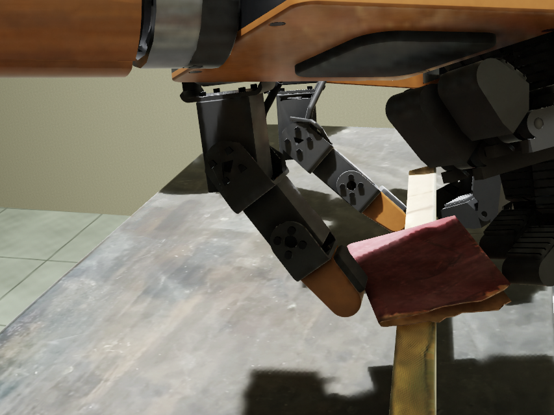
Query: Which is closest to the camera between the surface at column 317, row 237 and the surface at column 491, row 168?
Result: The surface at column 491, row 168
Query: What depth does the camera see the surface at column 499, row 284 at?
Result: 35.4 cm
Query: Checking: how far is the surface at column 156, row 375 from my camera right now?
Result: 46.8 cm
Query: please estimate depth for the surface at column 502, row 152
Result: 28.8 cm
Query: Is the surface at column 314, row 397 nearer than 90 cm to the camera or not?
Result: Yes
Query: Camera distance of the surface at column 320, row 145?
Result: 51.3 cm
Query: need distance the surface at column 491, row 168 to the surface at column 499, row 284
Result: 7.8 cm
